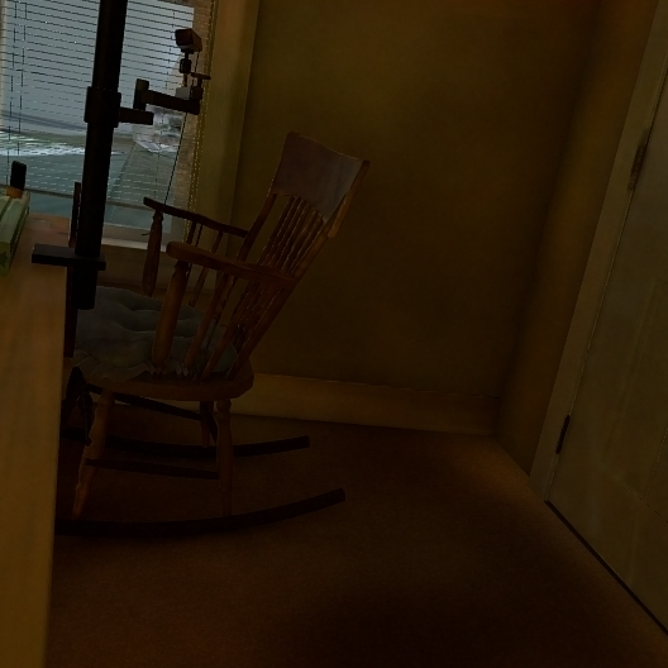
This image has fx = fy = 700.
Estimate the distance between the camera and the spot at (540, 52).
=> 2.19 m
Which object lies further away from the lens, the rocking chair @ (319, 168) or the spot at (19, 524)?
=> The rocking chair @ (319, 168)
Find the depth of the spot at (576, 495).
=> 1.99 m
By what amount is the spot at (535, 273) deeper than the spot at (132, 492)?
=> 0.61 m
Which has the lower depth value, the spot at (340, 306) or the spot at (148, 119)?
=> The spot at (148, 119)
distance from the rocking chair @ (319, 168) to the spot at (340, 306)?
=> 0.71 m
